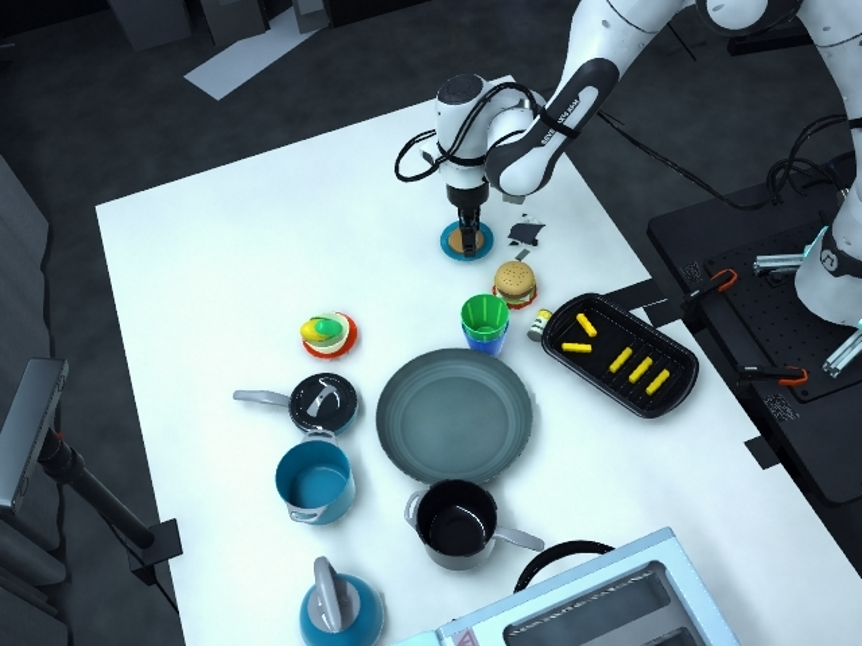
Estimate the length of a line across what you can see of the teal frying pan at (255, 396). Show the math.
True span: about 9.6 cm
Opposite edges: (234, 392), (289, 401)
Apparent span = sqrt((289 - 234)^2 + (401 - 392)^2) = 56 px
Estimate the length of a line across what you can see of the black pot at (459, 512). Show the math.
True span: about 12.6 cm
Opposite edges: (438, 565), (495, 501)
Apparent span = sqrt((495 - 438)^2 + (565 - 501)^2) = 86 px
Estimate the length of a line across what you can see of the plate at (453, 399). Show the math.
True span: about 25.3 cm
Opposite edges: (375, 418), (533, 413)
Apparent span = sqrt((533 - 375)^2 + (418 - 413)^2) = 158 px
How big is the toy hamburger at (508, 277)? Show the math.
True span: about 6.8 cm
Opposite edges: (495, 277), (534, 277)
Apparent span = 534 - 495 = 39 px
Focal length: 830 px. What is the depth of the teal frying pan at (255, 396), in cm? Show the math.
Distance from the camera = focal length * true span / apparent span = 830 * 9.6 / 56 = 142.3 cm
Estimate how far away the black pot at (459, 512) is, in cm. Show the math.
Distance from the camera = focal length * true span / apparent span = 830 * 12.6 / 86 = 121.6 cm
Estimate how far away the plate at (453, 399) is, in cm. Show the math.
Distance from the camera = focal length * true span / apparent span = 830 * 25.3 / 158 = 132.9 cm
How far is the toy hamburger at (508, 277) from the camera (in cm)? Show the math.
Distance from the camera = focal length * true span / apparent span = 830 * 6.8 / 39 = 144.7 cm
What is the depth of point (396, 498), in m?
1.285
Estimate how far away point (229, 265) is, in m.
1.568
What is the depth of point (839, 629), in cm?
113.5
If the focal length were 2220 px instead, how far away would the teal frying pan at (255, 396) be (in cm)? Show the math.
Distance from the camera = focal length * true span / apparent span = 2220 * 9.6 / 56 = 380.6 cm
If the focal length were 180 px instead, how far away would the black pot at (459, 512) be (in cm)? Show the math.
Distance from the camera = focal length * true span / apparent span = 180 * 12.6 / 86 = 26.4 cm
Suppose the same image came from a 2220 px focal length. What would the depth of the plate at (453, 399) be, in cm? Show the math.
Distance from the camera = focal length * true span / apparent span = 2220 * 25.3 / 158 = 355.5 cm
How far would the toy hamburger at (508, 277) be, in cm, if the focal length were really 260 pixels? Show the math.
Distance from the camera = focal length * true span / apparent span = 260 * 6.8 / 39 = 45.3 cm
